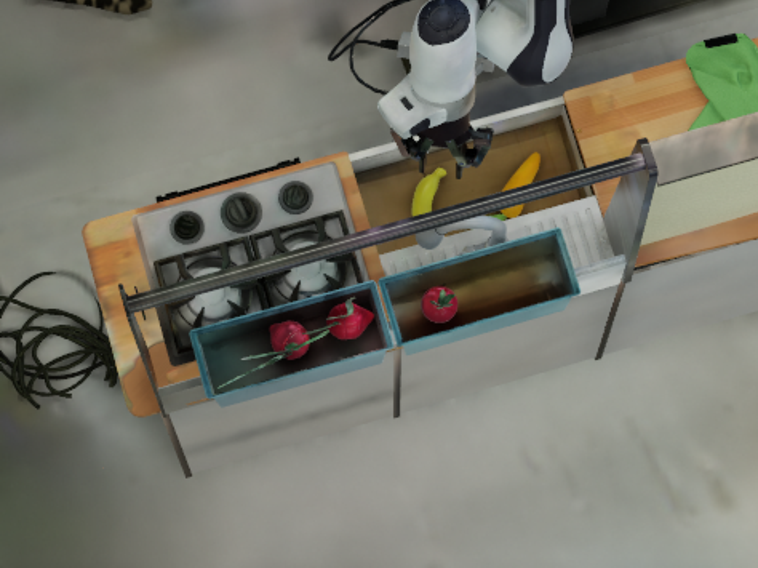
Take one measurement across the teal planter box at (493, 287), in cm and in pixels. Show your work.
Real size ≈ 26.2 cm
Edge pixels: (388, 318), (572, 265)
Apparent size = sqrt((572 - 388)^2 + (318 - 265)^2) = 191 px
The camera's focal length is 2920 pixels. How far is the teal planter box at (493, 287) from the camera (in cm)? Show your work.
Depth = focal length * real size / apparent size = 2920 * 26.2 / 191 = 400.5 cm
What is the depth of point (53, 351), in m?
4.682
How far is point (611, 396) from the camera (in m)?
4.701
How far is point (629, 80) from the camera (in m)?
4.244
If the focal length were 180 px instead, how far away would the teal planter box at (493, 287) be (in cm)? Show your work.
Depth = focal length * real size / apparent size = 180 * 26.2 / 191 = 24.7 cm
